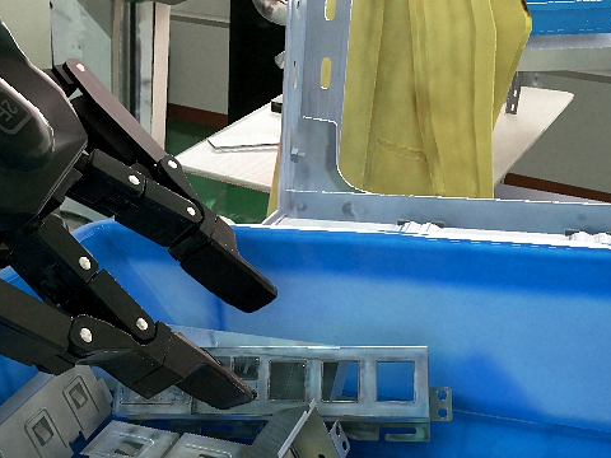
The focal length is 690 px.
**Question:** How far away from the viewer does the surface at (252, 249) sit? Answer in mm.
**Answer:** Roughly 297 mm.

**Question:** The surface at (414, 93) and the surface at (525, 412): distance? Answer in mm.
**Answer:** About 740 mm apart.

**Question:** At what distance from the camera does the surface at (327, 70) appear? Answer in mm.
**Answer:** Depth: 971 mm.

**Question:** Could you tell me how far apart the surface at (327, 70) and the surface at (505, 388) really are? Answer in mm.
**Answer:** Roughly 755 mm in a straight line.

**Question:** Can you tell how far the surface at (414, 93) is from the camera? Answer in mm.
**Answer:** Its depth is about 964 mm.

